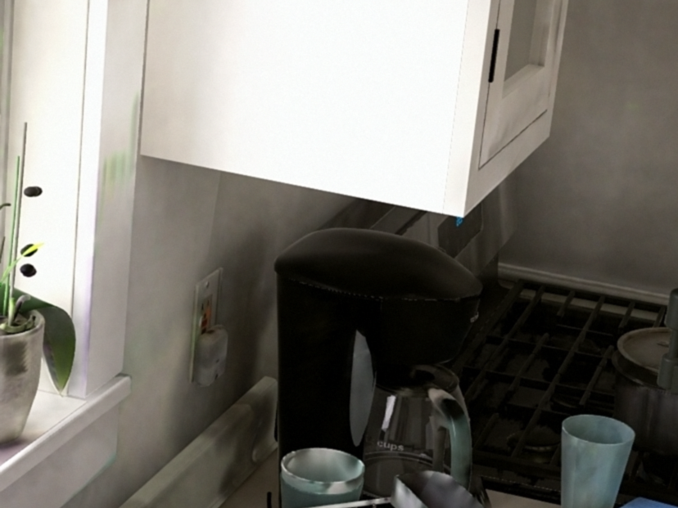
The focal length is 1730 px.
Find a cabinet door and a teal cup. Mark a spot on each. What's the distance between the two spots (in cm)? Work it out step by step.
Cabinet door: pixel (522, 26), depth ≈ 175.0 cm
Teal cup: pixel (592, 447), depth ≈ 203.0 cm
Offset in the image plane ≈ 45.9 cm
Depth offset = 203.0 − 175.0 = 28.0 cm
Distance = √(offset in the image plane² + depth offset²) = √(45.9² + 28.0²) = 53.8 cm
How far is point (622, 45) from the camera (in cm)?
285.0
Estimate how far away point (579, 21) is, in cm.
285.5
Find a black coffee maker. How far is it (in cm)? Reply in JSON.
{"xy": [424, 316], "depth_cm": 192.5}
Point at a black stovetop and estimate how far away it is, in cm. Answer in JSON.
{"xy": [498, 462], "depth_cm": 218.4}
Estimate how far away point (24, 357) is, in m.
1.481
